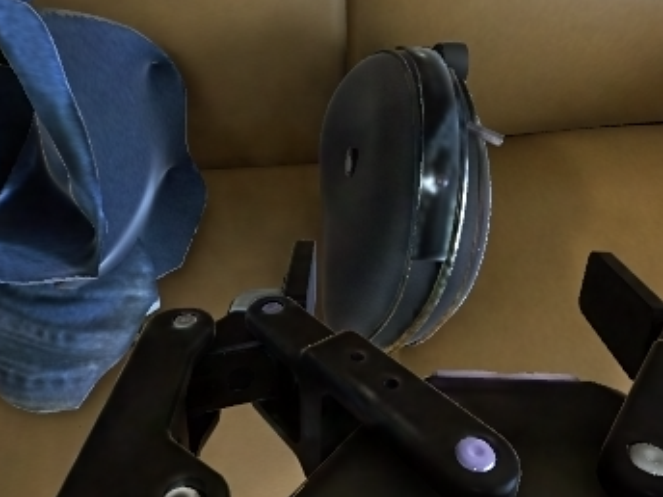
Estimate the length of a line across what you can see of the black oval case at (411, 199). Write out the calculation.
Actual size ≈ 23.3 cm
Endpoints: (411, 46), (411, 346)
Size in the image = 346 − 46 = 300 px
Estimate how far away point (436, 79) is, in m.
0.329
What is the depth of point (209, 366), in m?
0.104
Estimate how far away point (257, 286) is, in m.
0.458
